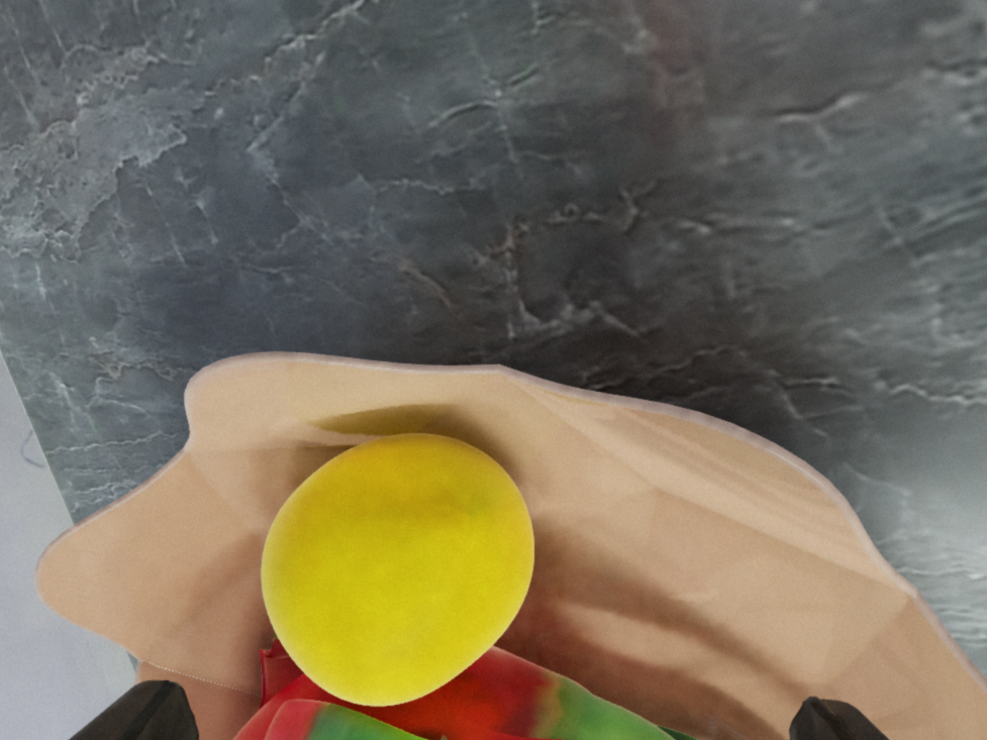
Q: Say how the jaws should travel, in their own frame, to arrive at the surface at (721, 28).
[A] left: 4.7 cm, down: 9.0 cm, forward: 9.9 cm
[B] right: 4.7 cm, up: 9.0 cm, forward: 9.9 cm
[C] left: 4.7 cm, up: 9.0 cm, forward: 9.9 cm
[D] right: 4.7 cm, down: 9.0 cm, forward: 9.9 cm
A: B
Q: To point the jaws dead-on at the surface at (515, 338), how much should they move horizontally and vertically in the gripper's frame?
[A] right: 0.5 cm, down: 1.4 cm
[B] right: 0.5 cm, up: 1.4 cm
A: B
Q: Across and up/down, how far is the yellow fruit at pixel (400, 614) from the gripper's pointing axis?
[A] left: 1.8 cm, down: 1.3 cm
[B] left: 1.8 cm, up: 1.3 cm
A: A
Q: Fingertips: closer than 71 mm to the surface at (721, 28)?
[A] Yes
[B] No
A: B
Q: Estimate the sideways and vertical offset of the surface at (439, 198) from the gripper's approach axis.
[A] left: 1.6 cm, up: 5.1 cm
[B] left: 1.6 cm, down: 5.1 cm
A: A
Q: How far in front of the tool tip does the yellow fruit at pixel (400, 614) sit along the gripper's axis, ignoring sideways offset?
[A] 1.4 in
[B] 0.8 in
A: A
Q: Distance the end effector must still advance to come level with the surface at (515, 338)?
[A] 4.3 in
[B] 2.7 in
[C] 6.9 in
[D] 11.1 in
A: A
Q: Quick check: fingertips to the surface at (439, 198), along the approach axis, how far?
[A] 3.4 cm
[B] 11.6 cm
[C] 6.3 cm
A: B
